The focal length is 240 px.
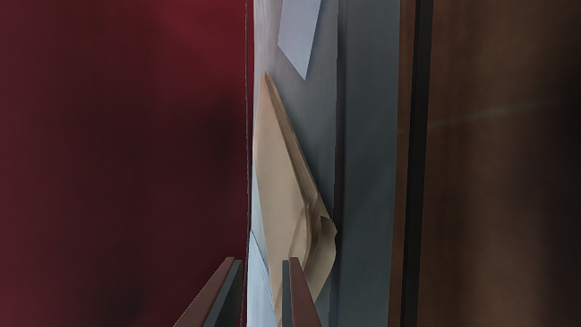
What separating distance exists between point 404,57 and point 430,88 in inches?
5.70

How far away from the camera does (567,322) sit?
1.252 feet

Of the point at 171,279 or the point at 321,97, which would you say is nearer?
the point at 321,97

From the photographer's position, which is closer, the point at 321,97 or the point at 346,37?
the point at 346,37

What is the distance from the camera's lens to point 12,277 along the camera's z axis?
1.918 ft

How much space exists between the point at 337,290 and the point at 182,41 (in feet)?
2.58

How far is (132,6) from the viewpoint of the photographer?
2.114 feet

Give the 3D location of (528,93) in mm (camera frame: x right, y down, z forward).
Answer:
(399, -119, 420)

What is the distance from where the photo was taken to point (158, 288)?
662 mm

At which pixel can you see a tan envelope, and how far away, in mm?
(287, 226), 152 mm

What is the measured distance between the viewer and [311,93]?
6.27 inches

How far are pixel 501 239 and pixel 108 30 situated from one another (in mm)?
1022

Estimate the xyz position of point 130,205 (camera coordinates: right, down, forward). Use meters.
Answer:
(-0.436, 0.113, 0.652)

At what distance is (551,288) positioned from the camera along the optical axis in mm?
398

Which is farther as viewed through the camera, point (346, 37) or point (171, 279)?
point (171, 279)

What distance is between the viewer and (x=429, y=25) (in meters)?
0.54

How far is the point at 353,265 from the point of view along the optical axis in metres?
0.14

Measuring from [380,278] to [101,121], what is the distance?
29.93 inches
